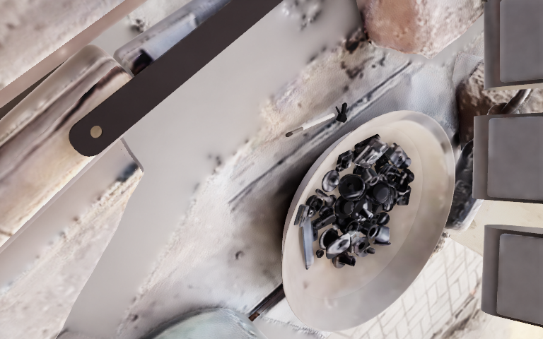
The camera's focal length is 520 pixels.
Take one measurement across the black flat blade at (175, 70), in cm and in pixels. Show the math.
Actual size: about 1.4 cm
Opposite edges: (161, 54), (185, 82)
Size in the image = sqrt((185 - 161)^2 + (82 - 54)^2) = 37 px
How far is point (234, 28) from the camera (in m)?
0.22
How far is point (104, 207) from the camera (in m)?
0.25
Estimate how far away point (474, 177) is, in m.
0.18
